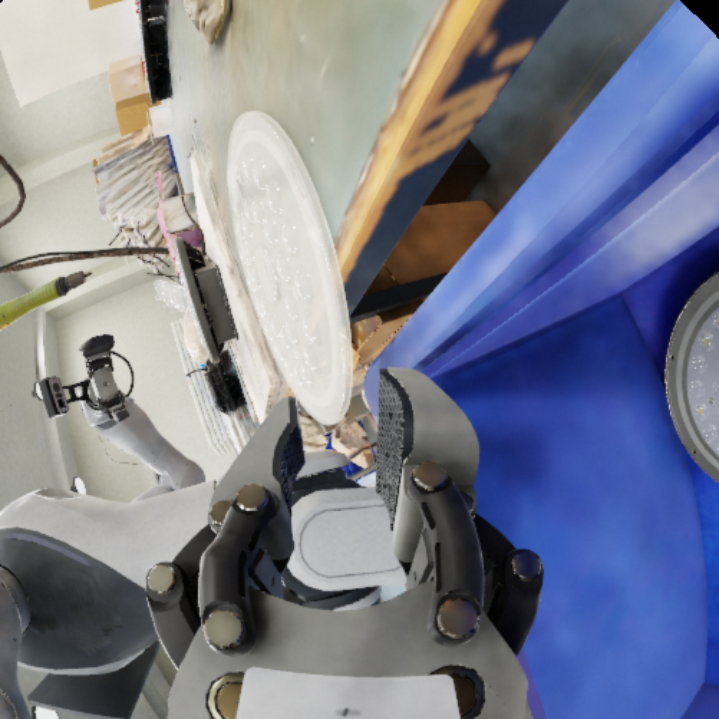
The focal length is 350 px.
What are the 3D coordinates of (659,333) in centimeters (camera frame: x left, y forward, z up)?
(-30.6, 27.2, 3.4)

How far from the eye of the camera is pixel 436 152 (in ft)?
0.261

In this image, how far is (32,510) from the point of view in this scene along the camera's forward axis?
294 mm

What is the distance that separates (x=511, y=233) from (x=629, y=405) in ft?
0.897

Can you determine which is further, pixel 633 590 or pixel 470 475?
pixel 633 590

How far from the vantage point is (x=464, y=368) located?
20.8 cm

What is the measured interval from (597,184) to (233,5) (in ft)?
0.676

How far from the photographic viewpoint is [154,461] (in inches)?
28.01

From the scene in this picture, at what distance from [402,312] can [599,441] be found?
0.486 meters

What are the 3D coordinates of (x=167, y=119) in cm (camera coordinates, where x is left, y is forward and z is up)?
(44.2, 62.5, 58.4)

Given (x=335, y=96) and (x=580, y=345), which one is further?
(x=580, y=345)

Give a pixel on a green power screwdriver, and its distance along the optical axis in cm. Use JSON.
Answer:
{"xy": [27, 304], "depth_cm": 40.4}

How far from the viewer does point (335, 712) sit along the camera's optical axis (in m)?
0.039

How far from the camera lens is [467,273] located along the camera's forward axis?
0.321 ft

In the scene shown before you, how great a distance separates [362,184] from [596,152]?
63mm

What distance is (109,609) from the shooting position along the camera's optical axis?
0.905 feet

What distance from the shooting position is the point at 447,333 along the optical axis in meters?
0.116

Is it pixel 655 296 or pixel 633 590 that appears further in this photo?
pixel 655 296
